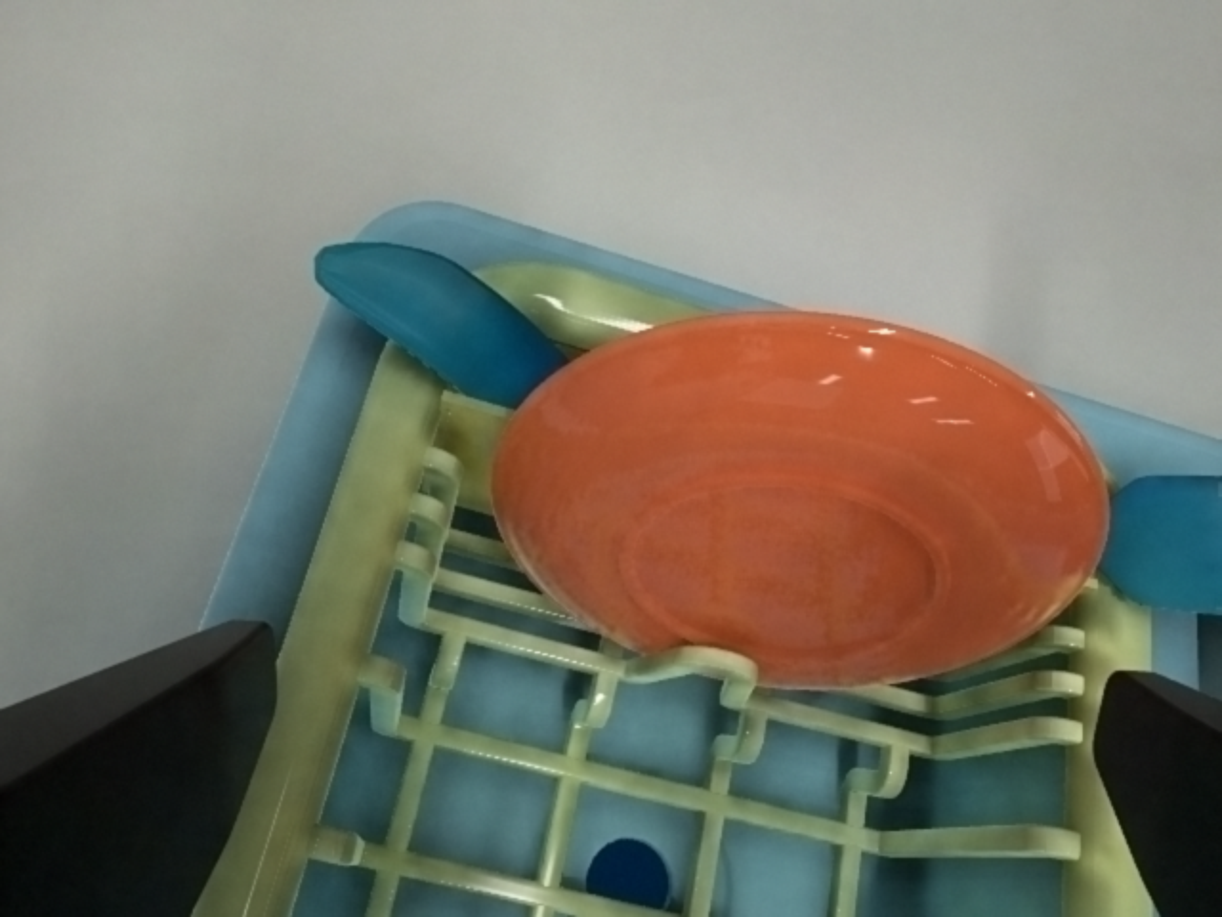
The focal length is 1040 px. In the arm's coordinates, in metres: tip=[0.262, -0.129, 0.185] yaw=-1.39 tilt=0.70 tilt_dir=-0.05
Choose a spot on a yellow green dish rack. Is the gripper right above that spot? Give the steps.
Yellow green dish rack: pixel (312, 669)
Where the gripper would land: (529, 773)
Error right in the picture ≈ -0.041 m
Error up in the picture ≈ 0.007 m
Picture right, in the arm's axes = (cos(yaw), sin(yaw)) = (cos(-1.39), sin(-1.39)) = (0.180, -0.984)
Picture up, in the arm's axes = (-sin(yaw), cos(yaw)) = (0.984, 0.180)
Move = error right × picture right + error up × picture up = -0.041 × (0.180, -0.984) + 0.007 × (0.984, 0.180) = (0.000, 0.042) m
Target = tip + move = (0.262, -0.129) + (0.000, 0.042) = (0.262, -0.087) m
Distance to move = √(0.000² + 0.042²) = 0.042 m
Lined up (within 0.02 m)? 0.042 ≥ 0.02, so no
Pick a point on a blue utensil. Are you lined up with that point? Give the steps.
Blue utensil: pixel (478, 319)
Where the gripper would land: (529, 773)
Error right in the picture ≈ -0.024 m
Error up in the picture ≈ 0.063 m
Picture right, in the arm's axes = (cos(yaw), sin(yaw)) = (cos(-1.39), sin(-1.39)) = (0.180, -0.984)
Picture up, in the arm's axes = (-sin(yaw), cos(yaw)) = (0.984, 0.180)
Move = error right × picture right + error up × picture up = -0.024 × (0.180, -0.984) + 0.063 × (0.984, 0.180) = (0.058, 0.035) m
Target = tip + move = (0.262, -0.129) + (0.058, 0.035) = (0.320, -0.094) m
Distance to move = √(0.058² + 0.035²) = 0.068 m
Lined up (within 0.02 m)? 0.068 ≥ 0.02, so no
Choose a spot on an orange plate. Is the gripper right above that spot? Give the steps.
Orange plate: pixel (923, 451)
Where the gripper would land: (529, 773)
Error right in the picture ≈ 0.036 m
Error up in the picture ≈ 0.038 m
Picture right, in the arm's axes = (cos(yaw), sin(yaw)) = (cos(-1.39), sin(-1.39)) = (0.180, -0.984)
Picture up, in the arm's axes = (-sin(yaw), cos(yaw)) = (0.984, 0.180)
Move = error right × picture right + error up × picture up = 0.036 × (0.180, -0.984) + 0.038 × (0.984, 0.180) = (0.044, -0.029) m
Target = tip + move = (0.262, -0.129) + (0.044, -0.029) = (0.306, -0.158) m
Distance to move = √(0.044² + (-0.029)²) = 0.053 m
Lined up (within 0.02 m)? 0.053 ≥ 0.02, so no
